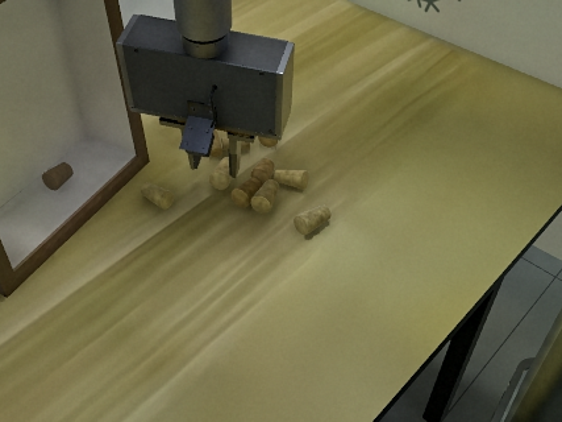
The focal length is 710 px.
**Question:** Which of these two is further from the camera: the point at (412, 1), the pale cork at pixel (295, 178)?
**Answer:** point at (412, 1)

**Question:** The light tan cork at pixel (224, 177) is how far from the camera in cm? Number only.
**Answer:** 75.6

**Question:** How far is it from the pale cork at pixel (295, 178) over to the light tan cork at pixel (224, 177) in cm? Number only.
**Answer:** 7.7

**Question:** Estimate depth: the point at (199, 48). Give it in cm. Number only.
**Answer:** 59.8

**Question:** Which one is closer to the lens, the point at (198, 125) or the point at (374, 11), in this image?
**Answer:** point at (198, 125)

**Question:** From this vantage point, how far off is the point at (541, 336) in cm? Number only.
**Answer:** 156.1

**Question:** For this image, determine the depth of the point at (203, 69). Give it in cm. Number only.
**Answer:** 61.5

